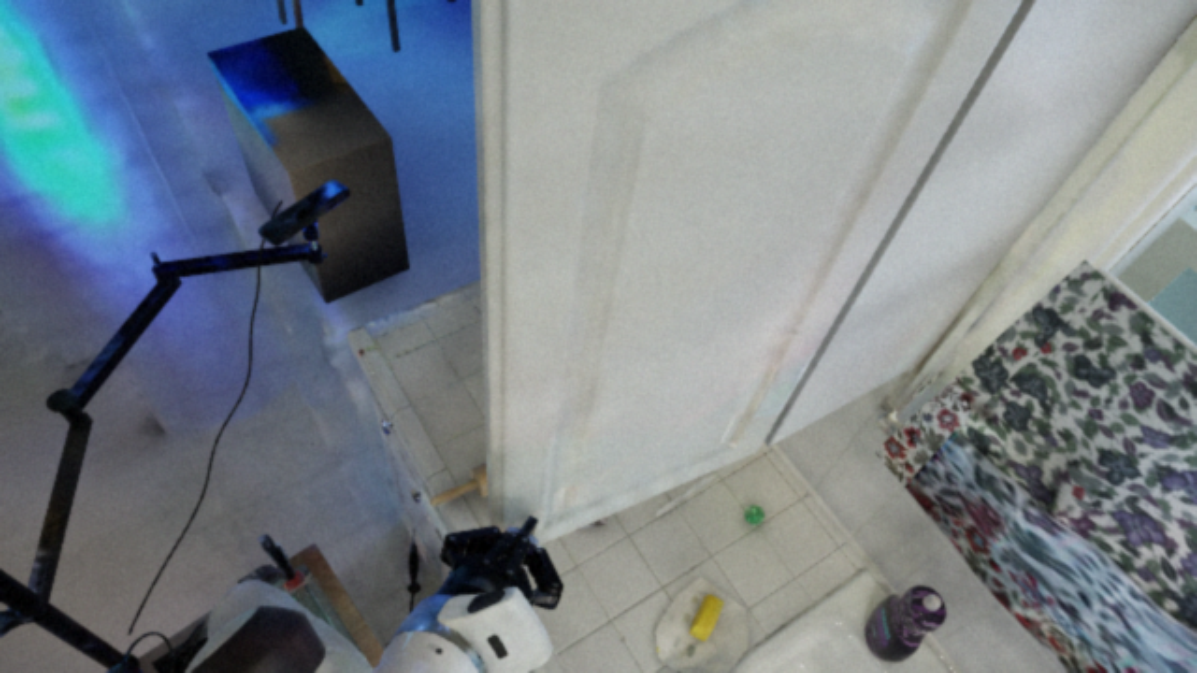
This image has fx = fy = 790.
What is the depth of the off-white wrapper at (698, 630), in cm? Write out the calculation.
True size: about 14.2 cm
Endpoints: (668, 610), (739, 657)
Apparent size = sqrt((739 - 668)^2 + (657 - 610)^2) = 85 px
Distance from the camera = focal length * true size / apparent size = 790 * 14.2 / 85 = 132.0 cm
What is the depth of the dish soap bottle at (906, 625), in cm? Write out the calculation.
True size: about 9.5 cm
Endpoints: (881, 600), (922, 641)
Apparent size = sqrt((922 - 881)^2 + (641 - 600)^2) = 58 px
Distance from the camera = focal length * true size / apparent size = 790 * 9.5 / 58 = 129.4 cm
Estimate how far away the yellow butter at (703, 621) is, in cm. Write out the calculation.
True size: about 7.6 cm
Endpoints: (697, 637), (716, 596)
Apparent size = sqrt((716 - 697)^2 + (637 - 596)^2) = 45 px
Distance from the camera = focal length * true size / apparent size = 790 * 7.6 / 45 = 133.4 cm
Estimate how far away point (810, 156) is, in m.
0.54
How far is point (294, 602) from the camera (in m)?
1.12
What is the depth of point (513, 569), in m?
0.75
